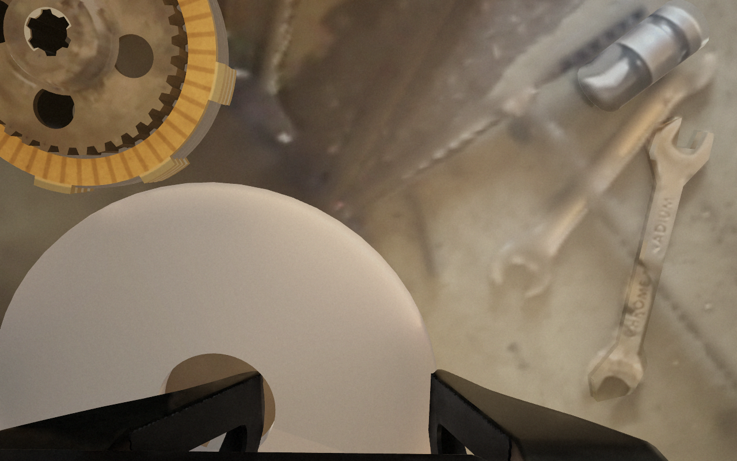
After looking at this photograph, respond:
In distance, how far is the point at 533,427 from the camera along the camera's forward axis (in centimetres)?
6.8

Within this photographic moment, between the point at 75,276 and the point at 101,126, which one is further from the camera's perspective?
the point at 101,126

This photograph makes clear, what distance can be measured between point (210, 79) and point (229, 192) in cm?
9.8

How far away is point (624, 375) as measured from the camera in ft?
0.761

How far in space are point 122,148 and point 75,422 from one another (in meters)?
0.158

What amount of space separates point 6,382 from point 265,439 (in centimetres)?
7.1

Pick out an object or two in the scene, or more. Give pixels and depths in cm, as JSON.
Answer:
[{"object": "open end spanner", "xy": [671, 172], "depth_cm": 21.7}, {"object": "steel socket", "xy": [631, 73], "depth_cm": 18.8}, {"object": "yellow friction plate", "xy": [197, 89], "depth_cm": 19.4}]

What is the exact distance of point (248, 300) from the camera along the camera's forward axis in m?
0.122

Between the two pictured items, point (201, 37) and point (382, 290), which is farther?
point (201, 37)

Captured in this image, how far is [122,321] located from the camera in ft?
0.403

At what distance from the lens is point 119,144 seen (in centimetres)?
19.0

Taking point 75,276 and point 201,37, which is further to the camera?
point 201,37

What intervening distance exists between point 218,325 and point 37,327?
0.047 m

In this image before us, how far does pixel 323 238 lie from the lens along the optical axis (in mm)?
119

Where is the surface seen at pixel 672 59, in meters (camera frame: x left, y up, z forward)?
(-0.123, 0.069, 0.190)

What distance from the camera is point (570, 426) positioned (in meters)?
0.069

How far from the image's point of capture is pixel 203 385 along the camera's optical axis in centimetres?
10.6

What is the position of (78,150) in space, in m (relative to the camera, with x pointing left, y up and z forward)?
(0.118, 0.033, 0.190)
